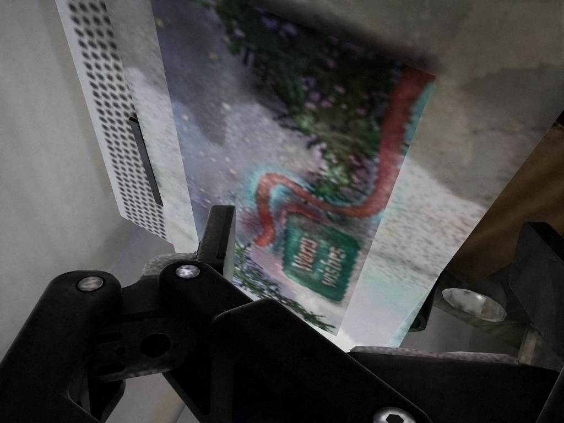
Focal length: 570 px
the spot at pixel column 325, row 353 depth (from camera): 0.090 metres.
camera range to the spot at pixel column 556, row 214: 0.743 metres.
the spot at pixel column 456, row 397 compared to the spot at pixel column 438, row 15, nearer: The spot at pixel column 456, row 397.
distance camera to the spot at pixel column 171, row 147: 0.217 metres.
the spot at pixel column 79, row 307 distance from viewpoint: 0.105 metres.
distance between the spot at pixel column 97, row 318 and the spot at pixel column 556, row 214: 0.749 metres.
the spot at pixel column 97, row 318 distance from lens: 0.104 metres.
